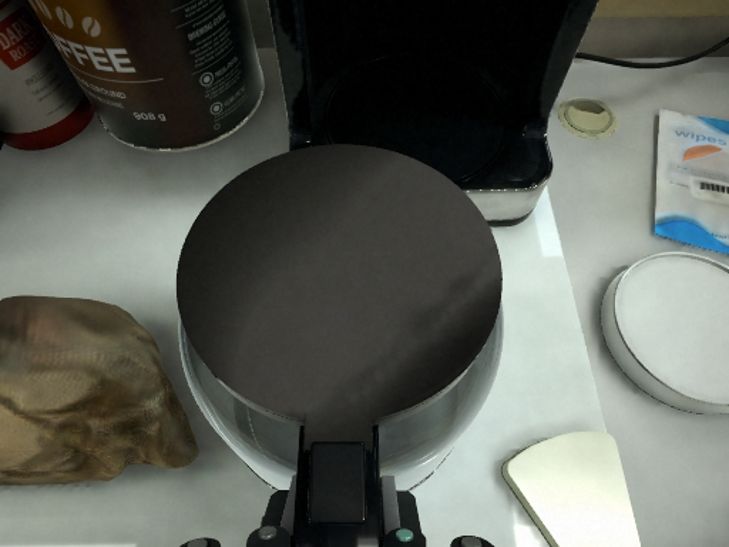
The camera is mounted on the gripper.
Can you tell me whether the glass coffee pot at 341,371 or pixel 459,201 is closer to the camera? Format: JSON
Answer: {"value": "glass coffee pot at 341,371"}
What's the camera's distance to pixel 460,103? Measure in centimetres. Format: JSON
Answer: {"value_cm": 41.5}
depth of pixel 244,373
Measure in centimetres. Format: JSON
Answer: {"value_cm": 16.4}
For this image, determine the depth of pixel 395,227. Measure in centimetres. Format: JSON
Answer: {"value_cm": 19.5}
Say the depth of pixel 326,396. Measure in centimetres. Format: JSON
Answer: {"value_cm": 16.1}
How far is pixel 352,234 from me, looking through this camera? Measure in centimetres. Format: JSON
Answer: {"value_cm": 19.2}
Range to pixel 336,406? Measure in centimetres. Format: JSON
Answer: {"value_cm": 15.9}
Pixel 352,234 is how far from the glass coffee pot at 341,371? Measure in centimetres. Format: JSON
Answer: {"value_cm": 5.4}
